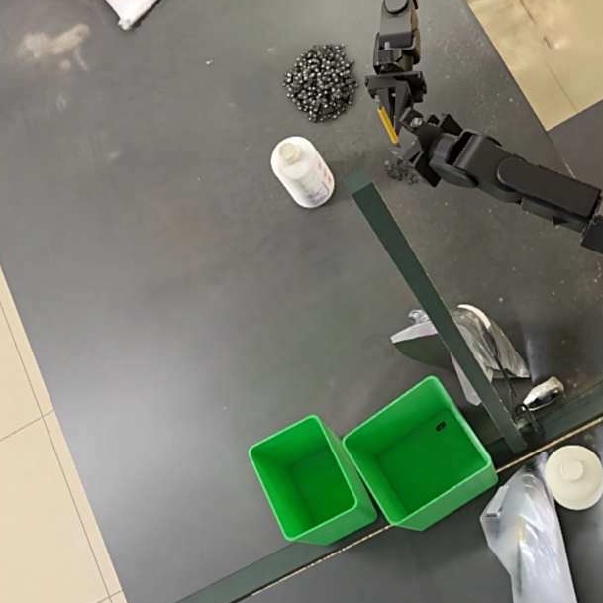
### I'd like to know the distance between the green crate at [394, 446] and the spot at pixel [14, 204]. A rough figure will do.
4 feet

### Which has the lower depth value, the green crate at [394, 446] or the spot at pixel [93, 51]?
The green crate at [394, 446]

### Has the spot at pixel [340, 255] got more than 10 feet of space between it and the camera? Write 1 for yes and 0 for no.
0

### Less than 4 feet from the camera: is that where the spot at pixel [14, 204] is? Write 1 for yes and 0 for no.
0

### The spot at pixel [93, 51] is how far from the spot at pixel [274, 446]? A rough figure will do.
4 feet

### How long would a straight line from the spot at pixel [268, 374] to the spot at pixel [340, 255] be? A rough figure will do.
1 foot

